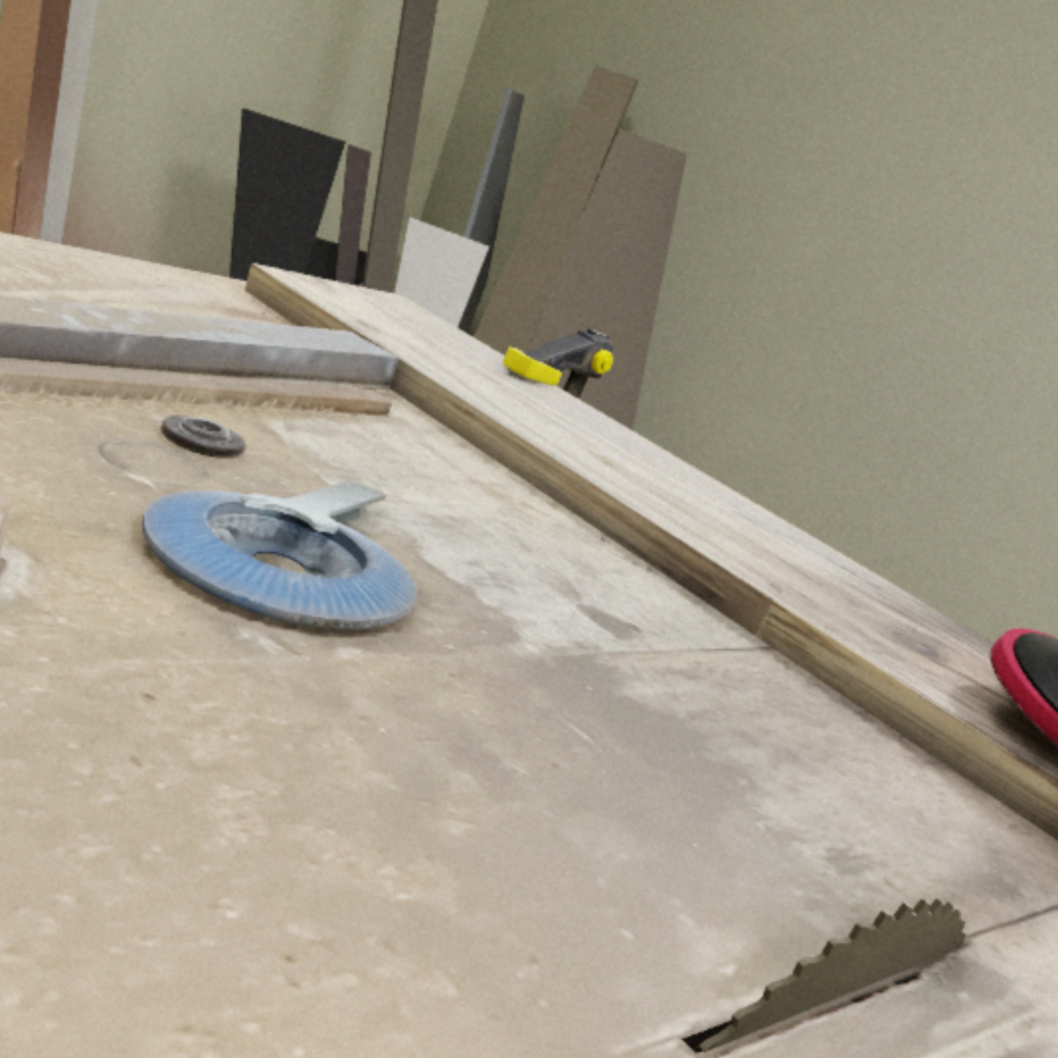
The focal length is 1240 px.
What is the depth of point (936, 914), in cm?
36.0
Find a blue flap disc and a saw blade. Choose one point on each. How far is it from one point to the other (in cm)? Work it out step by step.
Blue flap disc: at (349, 560), depth ≈ 50.0 cm
Saw blade: at (853, 971), depth ≈ 34.3 cm
Difference across the image ≈ 19.7 cm
Depth difference = 50.0 − 34.3 = 15.7 cm
Distance = √(difference across the image² + depth difference²) = √(19.7² + 15.7²) = 25.2 cm
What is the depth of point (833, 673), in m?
0.57
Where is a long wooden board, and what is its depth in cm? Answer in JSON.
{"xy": [637, 493], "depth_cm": 68.9}
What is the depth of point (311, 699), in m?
0.40
